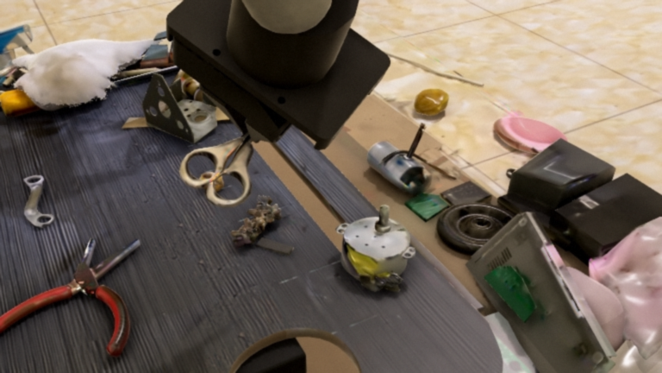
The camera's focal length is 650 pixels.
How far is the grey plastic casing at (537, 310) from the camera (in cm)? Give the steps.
Actual size ≈ 8.7 cm
Edges: (512, 328), (575, 284)
Size in pixels = √((575 - 512)² + (328 - 284)²) = 77 px
Distance = focal length · actual size / size in pixels = 650 · 8.7 / 77 = 73.4 cm
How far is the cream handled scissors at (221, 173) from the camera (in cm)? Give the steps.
Actual size ≈ 4.1 cm
Edges: (212, 146), (233, 207)
Size in pixels = √((233 - 212)² + (207 - 146)²) = 65 px
Distance = focal length · actual size / size in pixels = 650 · 4.1 / 65 = 41.0 cm
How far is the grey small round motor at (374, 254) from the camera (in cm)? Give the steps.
Actual size ≈ 5.2 cm
Edges: (344, 269), (410, 239)
Size in pixels = √((410 - 344)² + (269 - 239)²) = 72 px
Distance = focal length · actual size / size in pixels = 650 · 5.2 / 72 = 46.9 cm
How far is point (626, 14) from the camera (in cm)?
157.0
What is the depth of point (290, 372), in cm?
42.5
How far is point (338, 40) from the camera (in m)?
0.30
